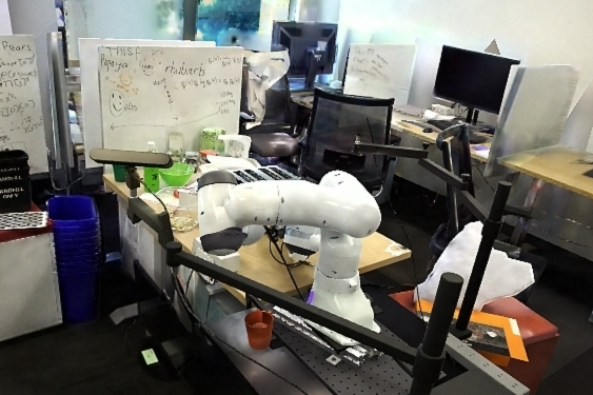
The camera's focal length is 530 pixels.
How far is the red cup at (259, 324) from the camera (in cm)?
138.6
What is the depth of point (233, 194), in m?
1.259
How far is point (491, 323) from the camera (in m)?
1.882
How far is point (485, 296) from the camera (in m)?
1.936
